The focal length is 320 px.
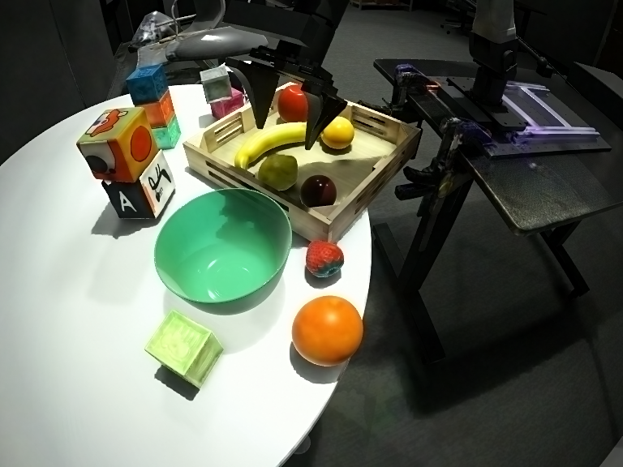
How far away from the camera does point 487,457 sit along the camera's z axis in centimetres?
78.5

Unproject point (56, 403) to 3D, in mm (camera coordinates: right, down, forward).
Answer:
(-315, 210, 273)

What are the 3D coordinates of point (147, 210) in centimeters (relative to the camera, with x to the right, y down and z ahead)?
(-24.1, -3.4, 43.4)

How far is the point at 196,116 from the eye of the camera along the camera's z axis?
657mm

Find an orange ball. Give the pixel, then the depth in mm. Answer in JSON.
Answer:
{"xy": [318, 337], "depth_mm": 284}

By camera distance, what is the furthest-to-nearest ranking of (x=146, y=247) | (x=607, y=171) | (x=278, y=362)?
(x=607, y=171)
(x=146, y=247)
(x=278, y=362)

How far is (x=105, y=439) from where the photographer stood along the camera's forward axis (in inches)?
10.13

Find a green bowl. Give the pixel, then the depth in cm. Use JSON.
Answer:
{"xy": [245, 228], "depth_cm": 41.0}

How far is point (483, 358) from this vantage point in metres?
1.016

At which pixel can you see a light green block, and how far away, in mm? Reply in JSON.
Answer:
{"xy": [187, 355], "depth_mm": 283}

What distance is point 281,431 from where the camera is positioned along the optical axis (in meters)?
0.283

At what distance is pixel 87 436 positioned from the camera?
25.5 centimetres

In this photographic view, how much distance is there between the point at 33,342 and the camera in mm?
319

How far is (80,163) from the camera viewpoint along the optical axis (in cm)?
56.7

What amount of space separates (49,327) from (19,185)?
0.446m

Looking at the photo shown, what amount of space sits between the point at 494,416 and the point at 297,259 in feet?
3.274

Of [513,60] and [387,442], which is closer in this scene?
[513,60]

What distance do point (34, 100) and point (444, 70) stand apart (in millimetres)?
1710

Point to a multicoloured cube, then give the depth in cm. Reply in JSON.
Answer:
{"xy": [127, 147], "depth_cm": 36.1}

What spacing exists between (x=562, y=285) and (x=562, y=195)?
43.60 inches
